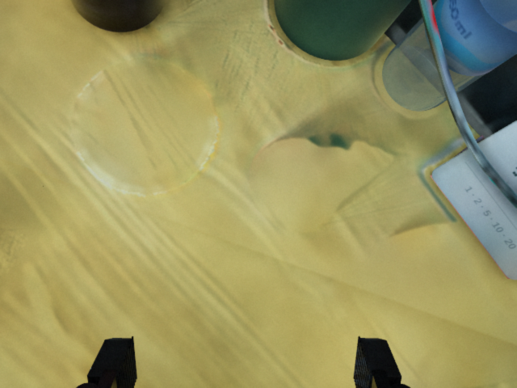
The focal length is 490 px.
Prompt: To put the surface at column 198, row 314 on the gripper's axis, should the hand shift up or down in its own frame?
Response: Down

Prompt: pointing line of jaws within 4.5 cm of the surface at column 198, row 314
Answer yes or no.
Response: No

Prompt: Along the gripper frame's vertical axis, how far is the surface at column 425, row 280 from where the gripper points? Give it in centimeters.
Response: Down: 10.1 cm

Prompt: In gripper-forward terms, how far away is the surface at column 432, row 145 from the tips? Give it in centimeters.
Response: 26.5 cm

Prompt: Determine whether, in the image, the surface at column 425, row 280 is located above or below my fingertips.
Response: Above

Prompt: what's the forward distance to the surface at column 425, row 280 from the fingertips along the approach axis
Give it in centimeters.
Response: 20.3 cm

